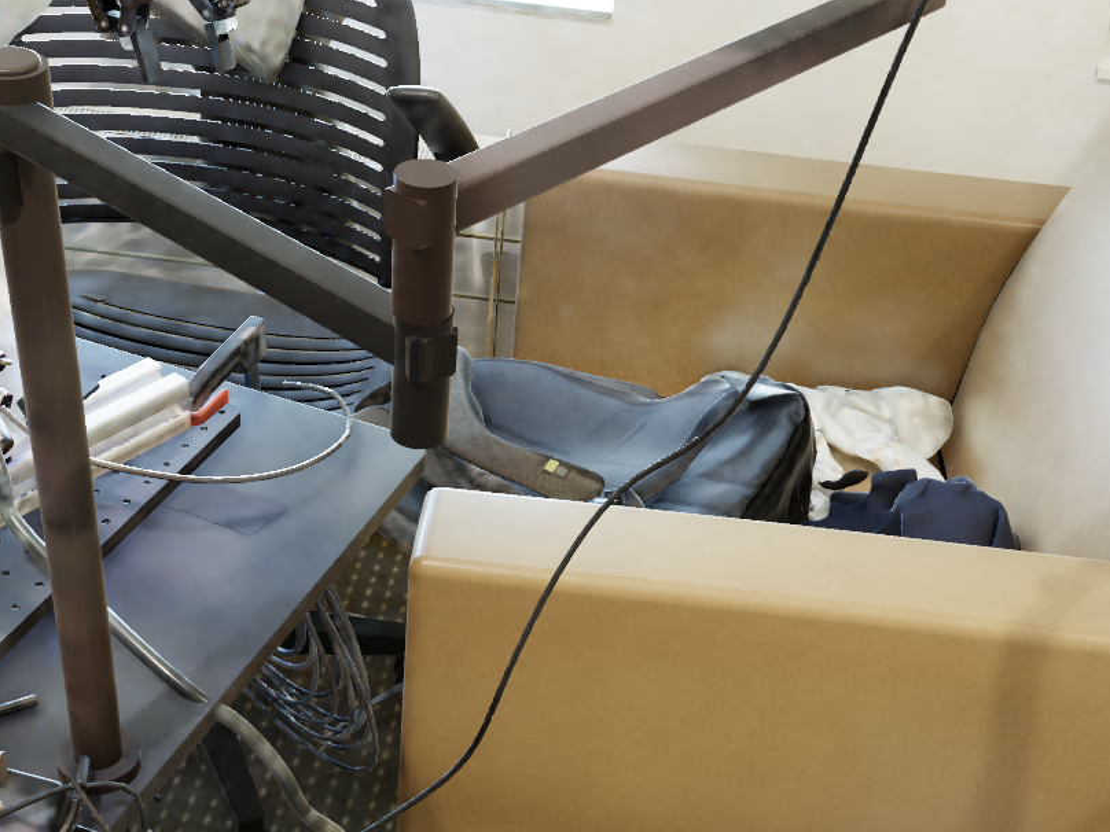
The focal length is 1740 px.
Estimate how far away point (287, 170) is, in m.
1.845
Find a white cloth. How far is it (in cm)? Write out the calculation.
Pixel: (923, 418)
Edge pixels: (904, 387), (940, 448)
Size in the image = √((940 - 904)² + (448 - 387)²) = 71 px
Physical size ≈ 7.7 cm
Distance = focal length · physical size / size in the image = 1740 · 7.7 / 71 = 188.7 cm
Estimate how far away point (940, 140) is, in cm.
200.1
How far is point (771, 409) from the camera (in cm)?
160.7
